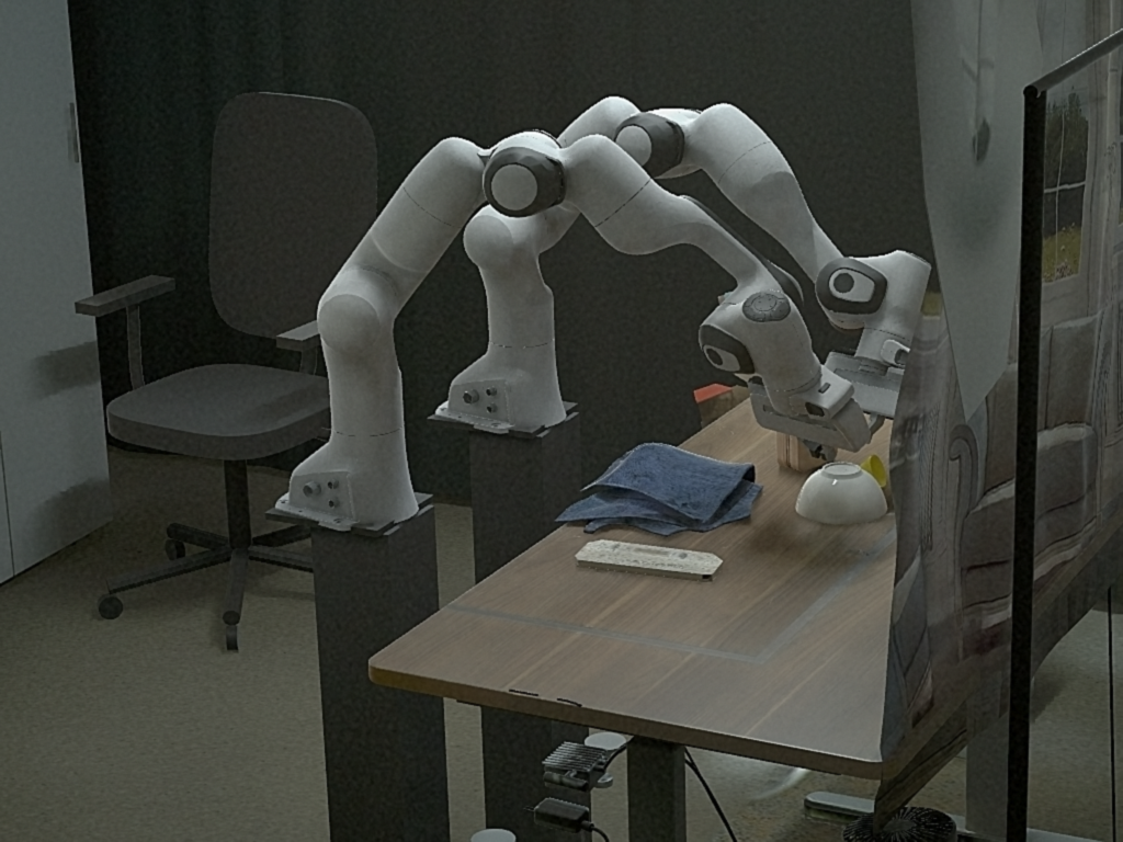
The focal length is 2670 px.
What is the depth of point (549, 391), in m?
4.497
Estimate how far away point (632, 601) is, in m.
3.759
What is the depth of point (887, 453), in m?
4.327
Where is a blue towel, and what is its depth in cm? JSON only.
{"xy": [689, 490], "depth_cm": 407.2}
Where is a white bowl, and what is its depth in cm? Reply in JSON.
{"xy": [825, 495], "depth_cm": 402.9}
